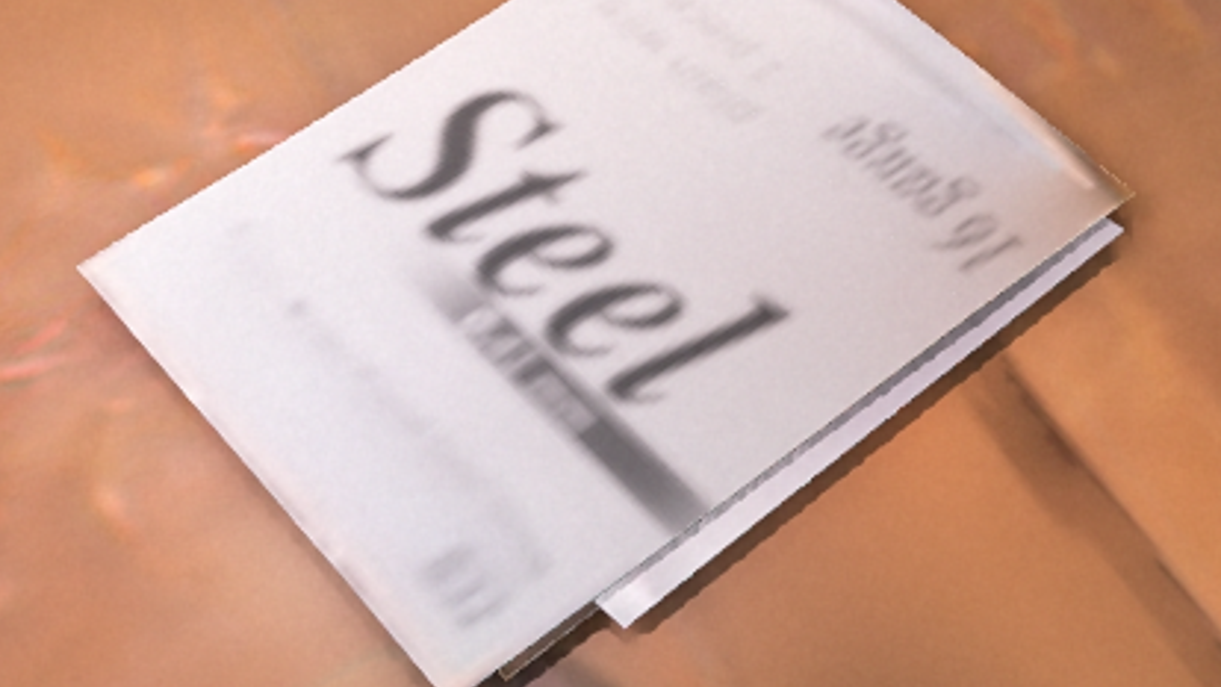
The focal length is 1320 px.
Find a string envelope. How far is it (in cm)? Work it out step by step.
Location: (682, 95)
Edge pixels: (265, 486), (905, 6)
Span in the image = √((905 − 265)² + (486 − 6)²) = 800 px
Real span ≈ 14.5 cm
Depth = focal length × real span / span in the image = 1320 × 14.5 / 800 = 23.9 cm
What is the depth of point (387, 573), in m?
0.20
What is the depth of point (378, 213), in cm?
23.1
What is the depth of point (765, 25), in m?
0.24
